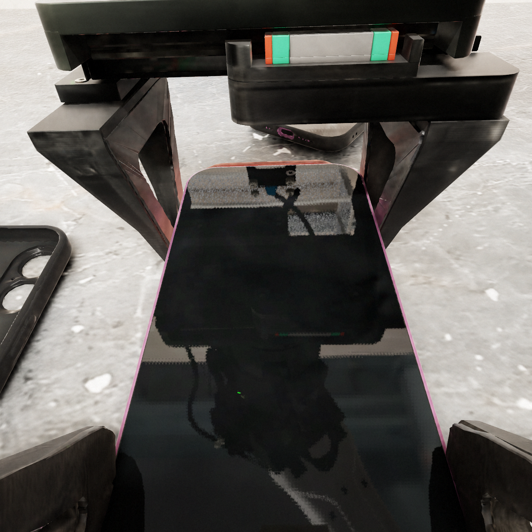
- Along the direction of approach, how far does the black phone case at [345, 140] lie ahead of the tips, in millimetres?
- About 175 millimetres along the axis.
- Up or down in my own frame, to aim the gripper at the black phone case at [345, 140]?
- In the gripper's own frame, pointing straight at the black phone case at [345, 140] requires the gripper to move up.
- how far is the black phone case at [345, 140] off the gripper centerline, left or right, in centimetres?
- 4.5 centimetres to the right to line up with the black phone case at [345, 140].
